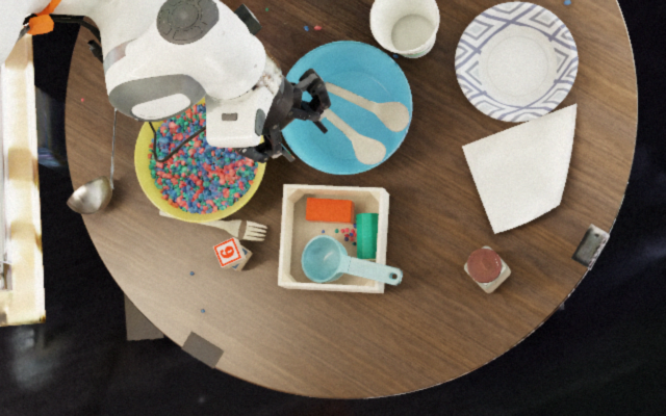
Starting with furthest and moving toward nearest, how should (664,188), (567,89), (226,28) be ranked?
1. (664,188)
2. (567,89)
3. (226,28)

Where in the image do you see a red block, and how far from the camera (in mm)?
(332, 213), 2463 mm

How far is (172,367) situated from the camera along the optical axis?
11.711 ft

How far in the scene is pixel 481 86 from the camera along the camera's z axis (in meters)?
2.47

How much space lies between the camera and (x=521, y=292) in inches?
96.51

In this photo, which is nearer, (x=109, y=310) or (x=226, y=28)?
(x=226, y=28)

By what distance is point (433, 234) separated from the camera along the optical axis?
8.124 feet

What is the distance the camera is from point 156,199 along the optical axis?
2.48 m

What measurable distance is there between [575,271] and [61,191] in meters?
1.47

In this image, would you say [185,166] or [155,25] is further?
[185,166]

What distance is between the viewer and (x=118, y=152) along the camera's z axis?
2.55m

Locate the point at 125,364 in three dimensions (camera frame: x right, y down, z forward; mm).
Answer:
(-393, 297, 3583)

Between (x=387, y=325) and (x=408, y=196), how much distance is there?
172mm

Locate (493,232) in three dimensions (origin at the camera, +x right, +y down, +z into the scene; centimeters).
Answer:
(21.0, 3.2, 246.5)

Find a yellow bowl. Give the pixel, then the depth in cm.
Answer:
(145, 179), 248.1 cm

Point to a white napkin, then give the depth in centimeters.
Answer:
(521, 162), 246.5 centimeters

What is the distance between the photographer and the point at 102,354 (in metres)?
3.59

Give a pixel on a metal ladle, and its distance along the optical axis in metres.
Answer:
(97, 188), 2.487 metres

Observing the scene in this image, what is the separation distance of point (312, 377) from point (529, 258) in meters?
0.32

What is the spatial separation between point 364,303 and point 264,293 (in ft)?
0.44

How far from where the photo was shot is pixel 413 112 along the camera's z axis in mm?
2498
